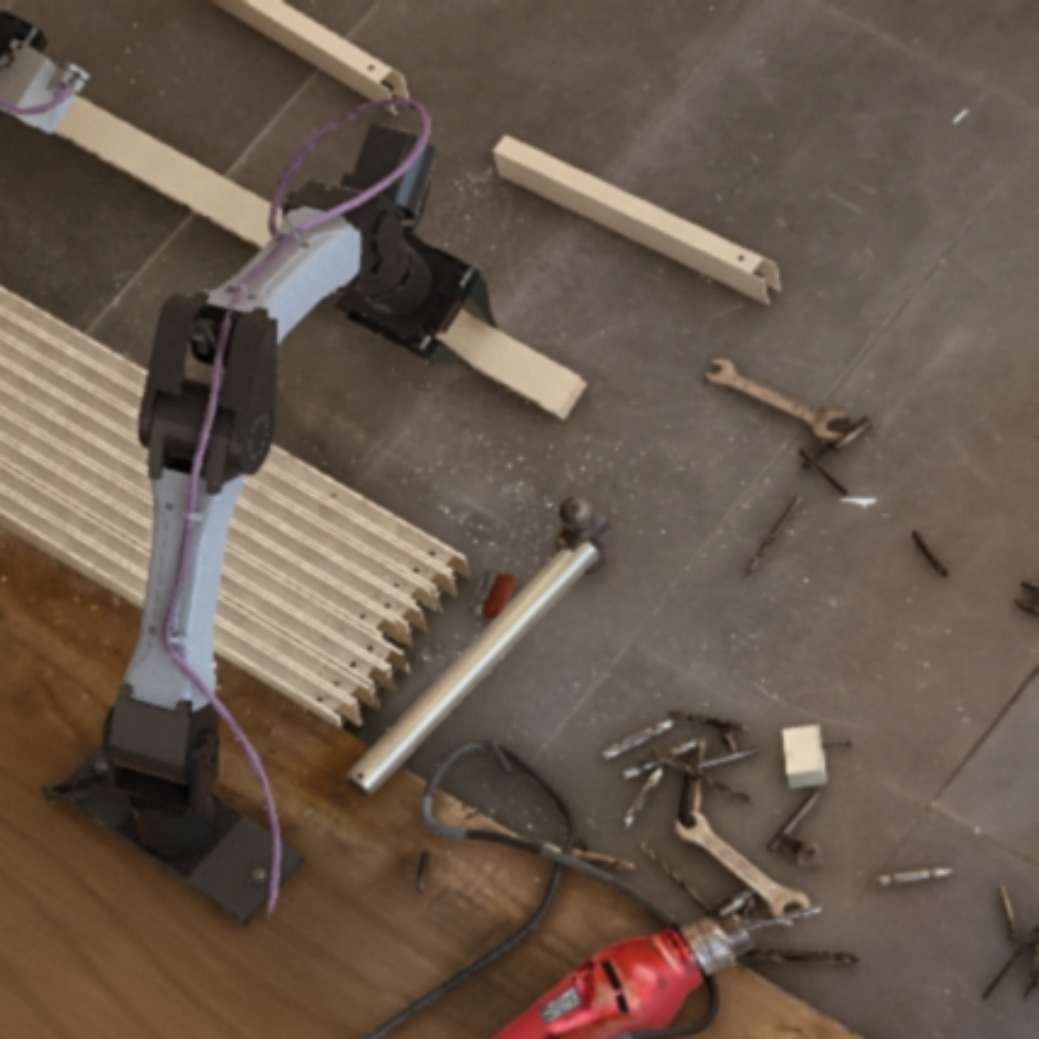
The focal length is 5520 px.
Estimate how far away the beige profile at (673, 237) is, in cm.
492.8
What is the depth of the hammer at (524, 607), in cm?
465.6
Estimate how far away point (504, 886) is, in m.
4.404
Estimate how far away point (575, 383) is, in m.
4.635
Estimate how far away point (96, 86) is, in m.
4.960
